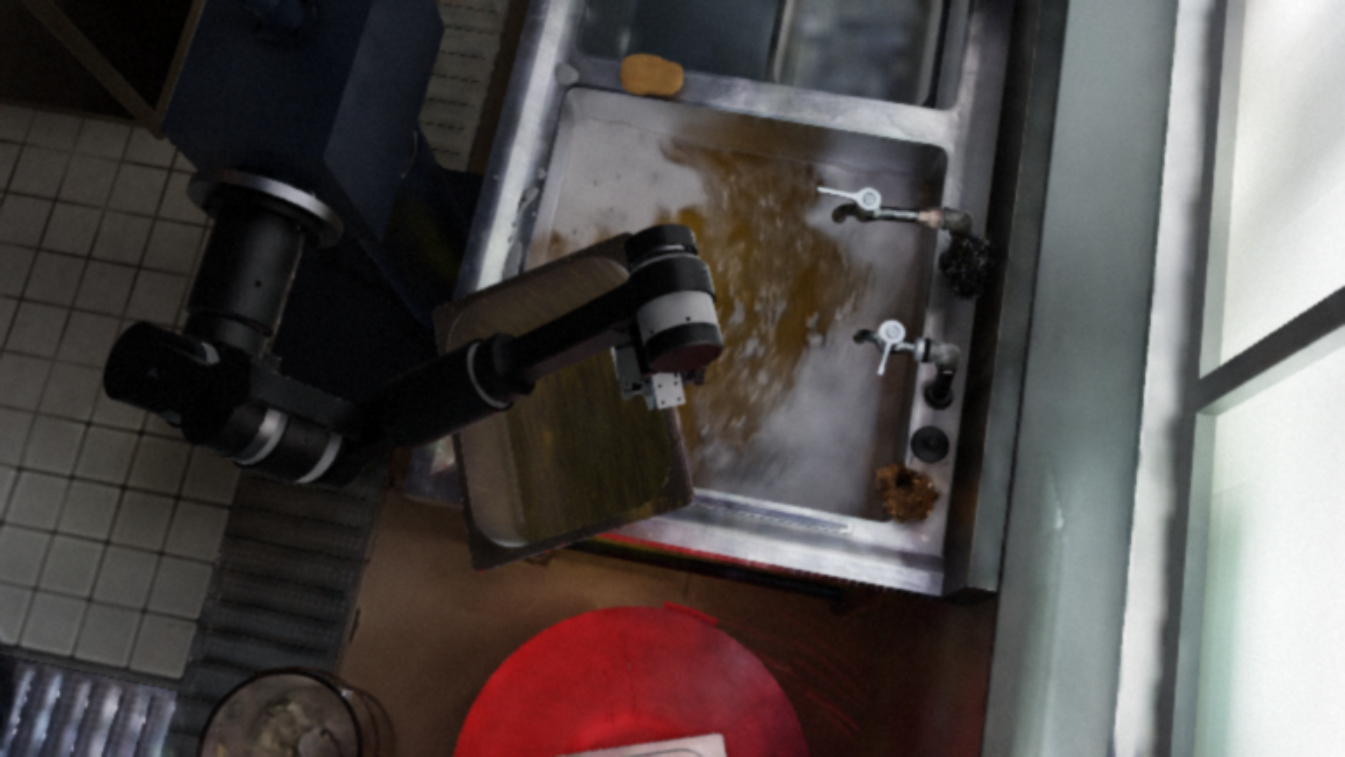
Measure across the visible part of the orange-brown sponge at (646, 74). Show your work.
Actual span: about 8.4 cm
Endpoints: (619, 74), (682, 74)
Span in pixels = 682 - 619 = 63 px
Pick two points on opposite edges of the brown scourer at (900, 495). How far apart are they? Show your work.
Actual span: about 6.3 cm
Endpoints: (884, 509), (924, 476)
Span in pixels = sqrt((924 - 884)^2 + (509 - 476)^2) = 52 px
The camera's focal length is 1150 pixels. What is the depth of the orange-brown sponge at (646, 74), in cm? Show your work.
Depth = focal length * actual span / span in pixels = 1150 * 8.4 / 63 = 153.3 cm
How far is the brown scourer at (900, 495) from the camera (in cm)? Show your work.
Depth = focal length * actual span / span in pixels = 1150 * 6.3 / 52 = 139.3 cm
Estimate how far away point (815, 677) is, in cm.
212.0
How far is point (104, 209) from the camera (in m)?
2.42
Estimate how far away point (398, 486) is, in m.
2.24
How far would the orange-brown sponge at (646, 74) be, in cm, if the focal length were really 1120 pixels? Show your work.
Depth = focal length * actual span / span in pixels = 1120 * 8.4 / 63 = 149.3 cm
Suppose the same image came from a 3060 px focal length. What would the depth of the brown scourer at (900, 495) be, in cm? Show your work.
Depth = focal length * actual span / span in pixels = 3060 * 6.3 / 52 = 370.7 cm
